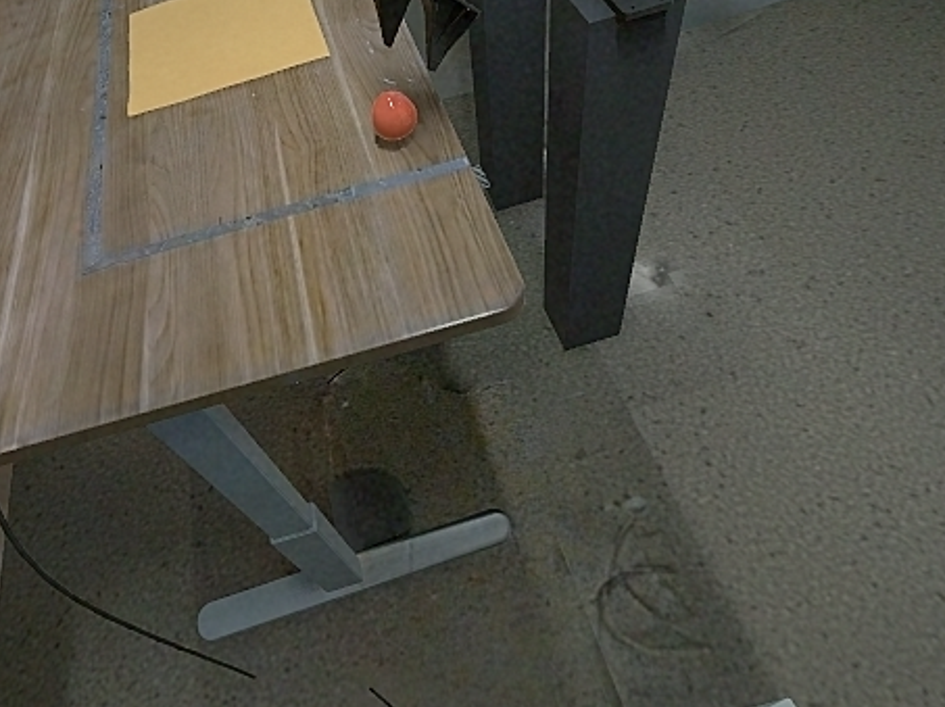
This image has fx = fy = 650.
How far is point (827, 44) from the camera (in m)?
2.049
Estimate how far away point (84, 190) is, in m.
0.853
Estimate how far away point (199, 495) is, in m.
1.517
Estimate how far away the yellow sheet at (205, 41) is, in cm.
101.9
